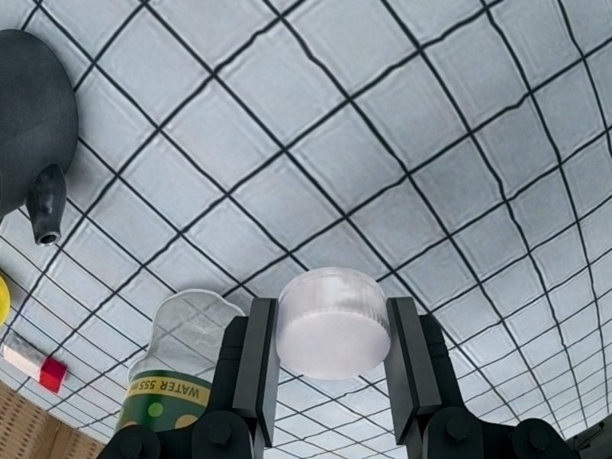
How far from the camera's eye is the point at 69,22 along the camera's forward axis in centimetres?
13.1

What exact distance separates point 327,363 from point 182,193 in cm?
12.2

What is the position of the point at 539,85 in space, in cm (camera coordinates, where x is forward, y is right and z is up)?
(14.6, 11.3, 7.1)

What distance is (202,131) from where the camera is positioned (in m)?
0.165

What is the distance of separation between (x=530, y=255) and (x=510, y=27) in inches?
5.46

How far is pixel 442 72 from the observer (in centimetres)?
14.7

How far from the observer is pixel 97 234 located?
0.198 metres

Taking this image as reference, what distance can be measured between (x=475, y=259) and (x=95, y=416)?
42.0 cm

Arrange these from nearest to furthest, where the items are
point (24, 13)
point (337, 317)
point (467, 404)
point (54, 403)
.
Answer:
point (337, 317) → point (24, 13) → point (467, 404) → point (54, 403)

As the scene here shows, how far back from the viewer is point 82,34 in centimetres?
13.6

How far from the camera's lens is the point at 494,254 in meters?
0.203

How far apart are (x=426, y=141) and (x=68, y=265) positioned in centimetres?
23.0

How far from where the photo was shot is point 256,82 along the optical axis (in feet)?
0.499

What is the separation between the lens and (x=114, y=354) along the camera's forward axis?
266 mm

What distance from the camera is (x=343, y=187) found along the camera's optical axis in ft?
0.593

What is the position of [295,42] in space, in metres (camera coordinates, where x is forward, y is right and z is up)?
(0.142, -0.005, 0.079)

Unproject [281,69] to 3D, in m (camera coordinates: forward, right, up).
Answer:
(0.149, -0.011, 0.069)

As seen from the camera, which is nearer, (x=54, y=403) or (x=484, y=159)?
(x=484, y=159)

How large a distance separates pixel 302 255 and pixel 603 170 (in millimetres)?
188

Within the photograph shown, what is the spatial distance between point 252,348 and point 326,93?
0.114 metres

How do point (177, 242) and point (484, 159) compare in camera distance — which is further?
point (177, 242)

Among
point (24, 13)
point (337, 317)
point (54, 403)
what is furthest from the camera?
point (54, 403)

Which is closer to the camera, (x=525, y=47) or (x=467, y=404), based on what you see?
(x=525, y=47)
